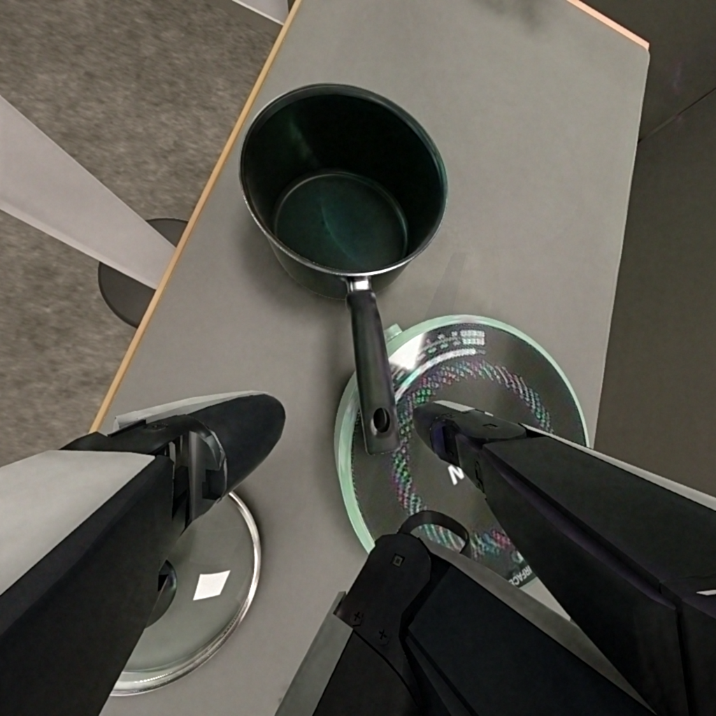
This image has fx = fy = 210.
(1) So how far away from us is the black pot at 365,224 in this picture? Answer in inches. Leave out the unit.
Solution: 10.9
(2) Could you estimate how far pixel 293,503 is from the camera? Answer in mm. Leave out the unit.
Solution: 235
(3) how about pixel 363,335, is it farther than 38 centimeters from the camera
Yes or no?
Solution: No.
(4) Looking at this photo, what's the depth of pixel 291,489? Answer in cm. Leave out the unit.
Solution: 23.6
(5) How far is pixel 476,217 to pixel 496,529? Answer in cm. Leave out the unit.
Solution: 38.7
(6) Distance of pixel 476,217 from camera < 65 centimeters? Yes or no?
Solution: Yes.
